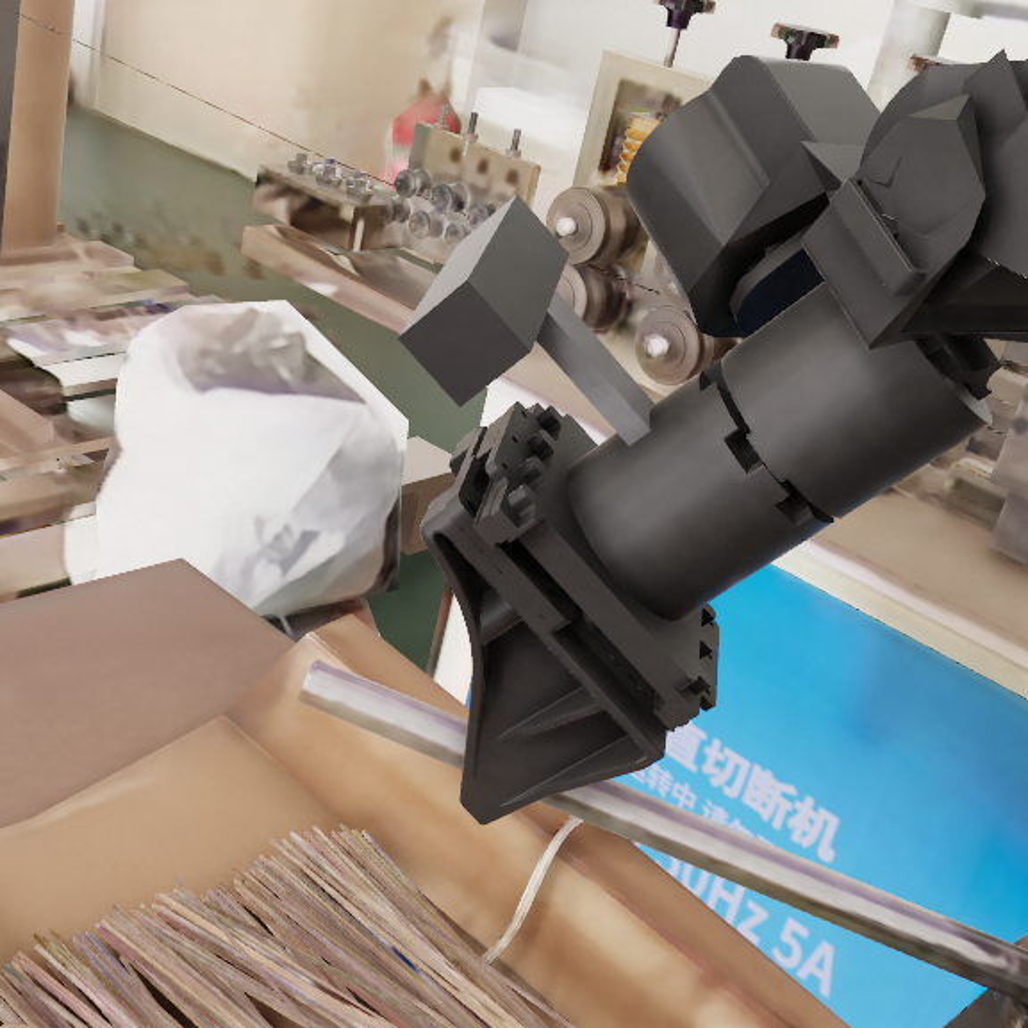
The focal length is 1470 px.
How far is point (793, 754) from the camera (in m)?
1.133
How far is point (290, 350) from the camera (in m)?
1.628
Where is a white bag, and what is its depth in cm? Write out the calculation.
Pixel: (202, 447)
Opposite edges: (109, 448), (403, 465)
Apparent span = √((403 - 109)² + (465 - 448)²) = 294 px
True span ≈ 34.0 cm
Depth = focal length × true span / apparent span = 1470 × 34.0 / 294 = 170.0 cm
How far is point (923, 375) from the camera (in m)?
0.374
